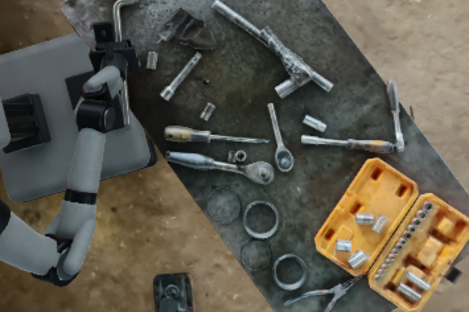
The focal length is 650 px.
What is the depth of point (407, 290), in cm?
141.0
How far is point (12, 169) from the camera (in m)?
2.064
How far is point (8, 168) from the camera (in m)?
2.066
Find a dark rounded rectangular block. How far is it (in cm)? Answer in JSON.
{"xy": [173, 303], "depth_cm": 216.0}
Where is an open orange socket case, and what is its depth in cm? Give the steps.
Location: (365, 195)
Edges: (339, 199), (458, 279)
Size in the image = √((458 − 339)² + (279 − 199)²) = 143 px
Physical size ≈ 30.2 cm
Distance = focal length × physical size ÷ size in the image = 650 × 30.2 ÷ 143 = 137.3 cm
